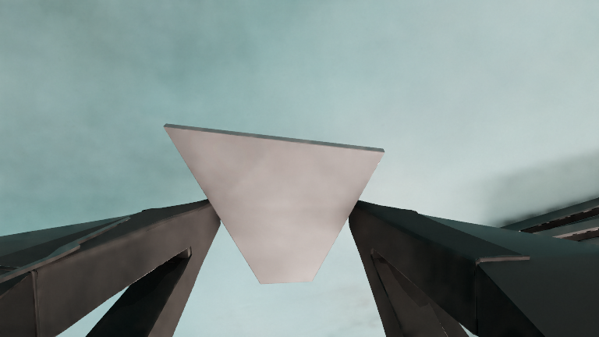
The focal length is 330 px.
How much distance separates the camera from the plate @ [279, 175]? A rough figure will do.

About 4 in.

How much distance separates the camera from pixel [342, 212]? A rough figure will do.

About 4 in.

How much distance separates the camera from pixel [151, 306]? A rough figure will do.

About 3 in.

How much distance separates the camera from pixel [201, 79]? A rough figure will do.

About 7 in.

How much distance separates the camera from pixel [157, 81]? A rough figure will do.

About 7 in.

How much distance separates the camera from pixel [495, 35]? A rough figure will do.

About 6 in.

